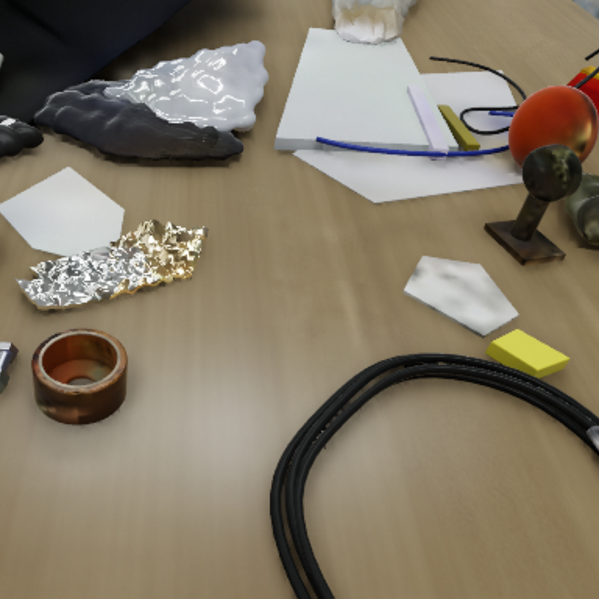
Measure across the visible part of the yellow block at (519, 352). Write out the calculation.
Actual span ≈ 4.0 cm
Edge pixels: (496, 339), (556, 372)
Span in the image = √((556 - 496)² + (372 - 339)²) = 68 px
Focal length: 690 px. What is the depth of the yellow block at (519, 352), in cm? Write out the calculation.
Distance from the camera = focal length × actual span / span in the image = 690 × 4.0 / 68 = 40.6 cm
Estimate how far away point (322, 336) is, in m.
0.422
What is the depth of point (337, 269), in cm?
47.8
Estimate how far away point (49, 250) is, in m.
0.459
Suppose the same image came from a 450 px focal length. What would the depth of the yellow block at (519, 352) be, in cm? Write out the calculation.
Distance from the camera = focal length × actual span / span in the image = 450 × 4.0 / 68 = 26.5 cm
